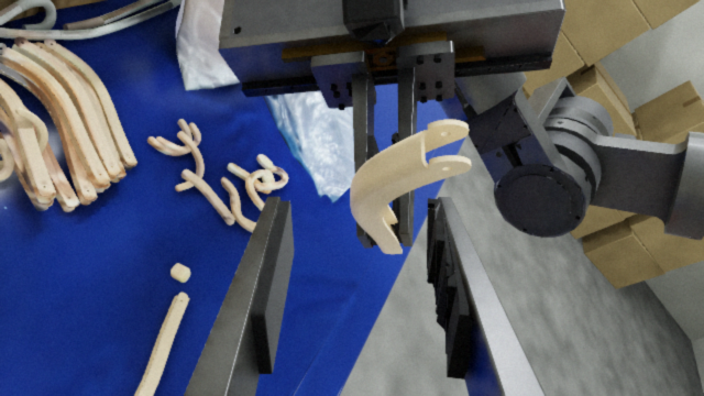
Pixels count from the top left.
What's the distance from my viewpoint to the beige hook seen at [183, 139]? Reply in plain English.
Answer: Roughly 44 cm from the viewpoint.
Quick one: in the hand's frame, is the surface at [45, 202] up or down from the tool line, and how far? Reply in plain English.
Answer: For the arm to point straight at the surface at [45, 202], its up/down shift in the tool frame is 8 cm down.
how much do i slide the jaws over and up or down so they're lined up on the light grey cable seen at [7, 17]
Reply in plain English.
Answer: It needs 27 cm to the left and 2 cm up.
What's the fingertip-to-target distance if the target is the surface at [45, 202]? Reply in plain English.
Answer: Close to 28 cm.
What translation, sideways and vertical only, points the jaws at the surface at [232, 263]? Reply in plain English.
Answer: It needs 11 cm to the left and 19 cm down.
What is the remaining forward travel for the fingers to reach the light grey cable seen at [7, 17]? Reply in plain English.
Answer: 26 cm or so.
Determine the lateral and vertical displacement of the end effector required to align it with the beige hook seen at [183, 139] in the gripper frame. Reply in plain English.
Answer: The sideways and vertical offset from the gripper's axis to the beige hook seen at [183, 139] is 16 cm to the left and 9 cm down.
